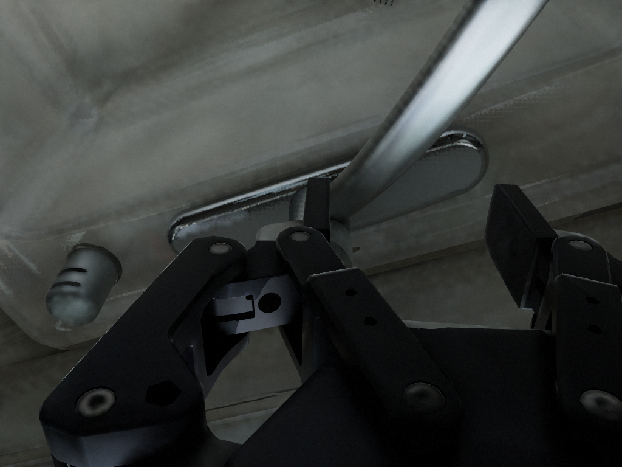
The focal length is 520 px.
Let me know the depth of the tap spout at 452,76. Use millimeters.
211 millimetres

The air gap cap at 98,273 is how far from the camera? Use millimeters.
419 millimetres

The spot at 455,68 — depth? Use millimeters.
208 millimetres

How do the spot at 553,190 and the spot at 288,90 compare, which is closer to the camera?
the spot at 553,190

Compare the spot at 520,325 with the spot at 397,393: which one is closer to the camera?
the spot at 397,393

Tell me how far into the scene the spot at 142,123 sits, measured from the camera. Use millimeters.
526 millimetres

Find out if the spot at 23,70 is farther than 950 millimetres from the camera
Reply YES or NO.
NO

